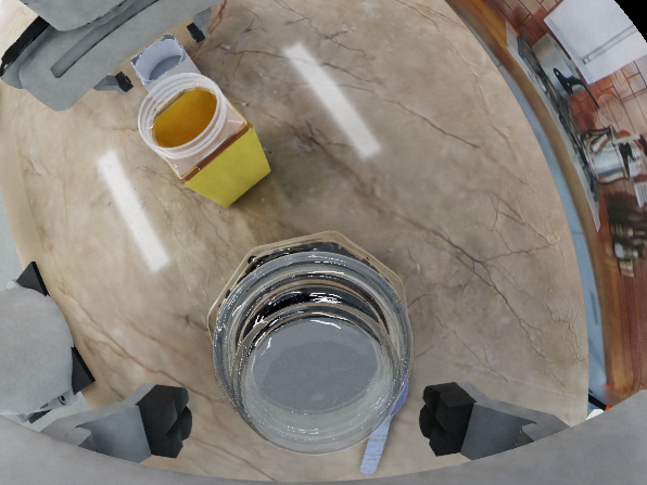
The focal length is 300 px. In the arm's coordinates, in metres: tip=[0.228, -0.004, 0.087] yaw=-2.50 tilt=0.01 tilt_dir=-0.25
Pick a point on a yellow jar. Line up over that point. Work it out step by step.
Yellow jar: pixel (191, 144)
Going straight down, the gripper lands at: (306, 392)
Gap right in the image ~ -0.057 m
Gap up in the image ~ 0.104 m
Image right, in the arm's axes = (cos(yaw), sin(yaw)) = (cos(-2.50), sin(-2.50)) = (-0.801, -0.598)
Image up, in the arm's axes = (-sin(yaw), cos(yaw)) = (0.598, -0.801)
Move = gap right * image right + gap up * image up = -0.057 * (-0.801, -0.598) + 0.104 * (0.598, -0.801) = (0.108, -0.049) m
Goal = tip + move = (0.228, -0.004) + (0.108, -0.049) = (0.336, -0.053) m
Length of the move = sqrt(0.108**2 + (-0.049)**2) = 0.119 m
Lined up before the move (within 0.02 m)? 0.119 >= 0.02, so no
